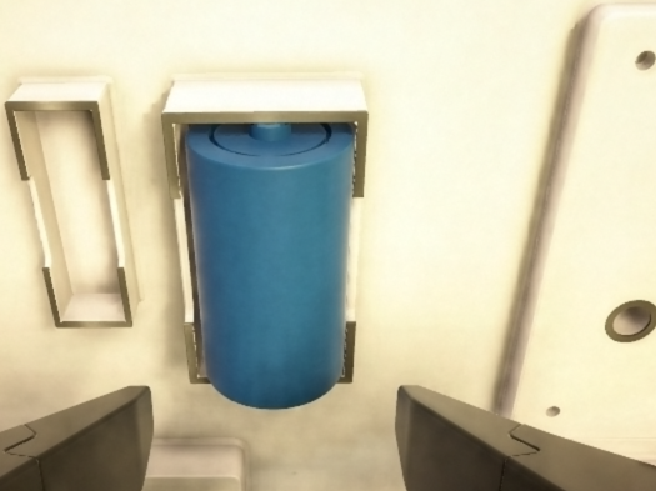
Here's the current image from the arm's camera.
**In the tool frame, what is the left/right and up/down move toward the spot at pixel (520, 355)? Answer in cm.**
In the end effector's frame, pointing the fingers straight at the spot at pixel (520, 355) calls for a shift of 6.2 centimeters to the right and 1.2 centimeters down.

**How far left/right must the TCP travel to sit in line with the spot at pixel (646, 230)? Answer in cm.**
For the spot at pixel (646, 230): 8.2 centimeters to the right.

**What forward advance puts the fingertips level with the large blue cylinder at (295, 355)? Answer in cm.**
1.5 centimeters along the approach axis.

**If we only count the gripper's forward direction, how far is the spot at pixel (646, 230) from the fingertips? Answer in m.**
That'd be 0.034 meters.

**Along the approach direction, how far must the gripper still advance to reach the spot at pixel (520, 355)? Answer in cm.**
Approx. 4.3 centimeters.

